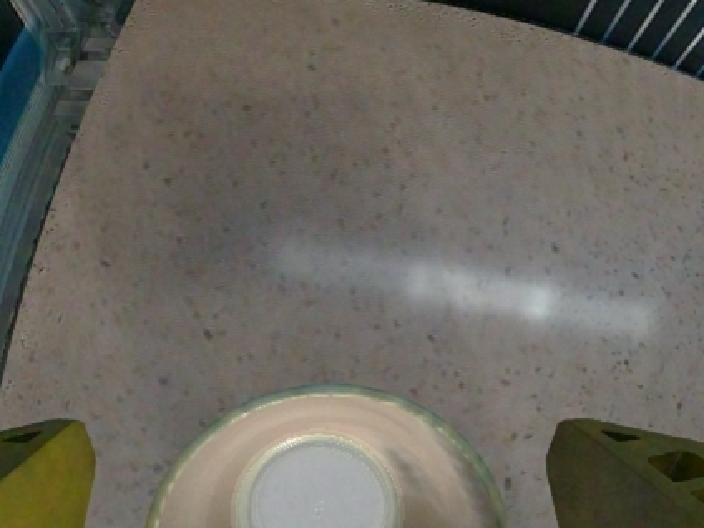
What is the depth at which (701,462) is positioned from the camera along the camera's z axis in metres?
0.070

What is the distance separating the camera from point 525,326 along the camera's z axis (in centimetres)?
21.8

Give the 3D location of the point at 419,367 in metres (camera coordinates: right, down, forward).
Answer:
(0.027, 0.041, 0.209)

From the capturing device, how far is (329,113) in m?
0.245

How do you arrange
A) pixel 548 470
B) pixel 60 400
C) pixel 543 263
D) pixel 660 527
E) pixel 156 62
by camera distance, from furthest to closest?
pixel 156 62 > pixel 543 263 > pixel 60 400 > pixel 548 470 > pixel 660 527

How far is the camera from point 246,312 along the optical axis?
21.1 cm

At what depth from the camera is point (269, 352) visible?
0.206 metres

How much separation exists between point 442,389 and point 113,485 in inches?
5.44

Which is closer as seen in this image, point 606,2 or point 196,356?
point 196,356

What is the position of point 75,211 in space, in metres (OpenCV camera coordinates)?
(-0.126, -0.026, 0.220)

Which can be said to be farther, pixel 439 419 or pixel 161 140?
pixel 161 140

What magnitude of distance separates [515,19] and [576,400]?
215 mm

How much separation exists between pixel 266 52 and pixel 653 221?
0.214 metres

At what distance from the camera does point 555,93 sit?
0.261 metres

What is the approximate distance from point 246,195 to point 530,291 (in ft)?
0.429

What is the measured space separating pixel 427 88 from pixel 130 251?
16.1 cm

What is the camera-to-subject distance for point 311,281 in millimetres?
217

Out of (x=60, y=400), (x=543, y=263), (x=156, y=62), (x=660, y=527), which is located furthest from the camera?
(x=156, y=62)

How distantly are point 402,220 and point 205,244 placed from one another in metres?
0.085

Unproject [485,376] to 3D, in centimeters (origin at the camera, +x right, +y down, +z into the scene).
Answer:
(5.5, 4.5, 21.0)

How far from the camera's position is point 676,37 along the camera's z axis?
0.262m

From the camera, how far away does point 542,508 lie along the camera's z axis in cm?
19.3

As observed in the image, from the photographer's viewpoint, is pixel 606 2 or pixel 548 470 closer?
pixel 548 470
